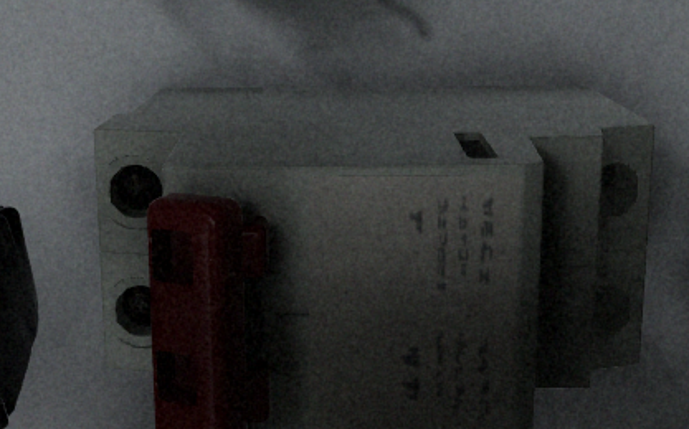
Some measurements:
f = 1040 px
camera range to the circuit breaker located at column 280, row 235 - 11.1 centimeters.
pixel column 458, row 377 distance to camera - 11.5 centimeters.
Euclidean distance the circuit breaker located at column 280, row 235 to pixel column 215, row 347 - 1.4 centimeters.
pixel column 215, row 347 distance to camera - 10.6 centimeters.
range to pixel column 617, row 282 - 13.6 centimeters.
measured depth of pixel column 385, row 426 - 11.6 centimeters.
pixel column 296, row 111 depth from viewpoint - 14.5 centimeters.
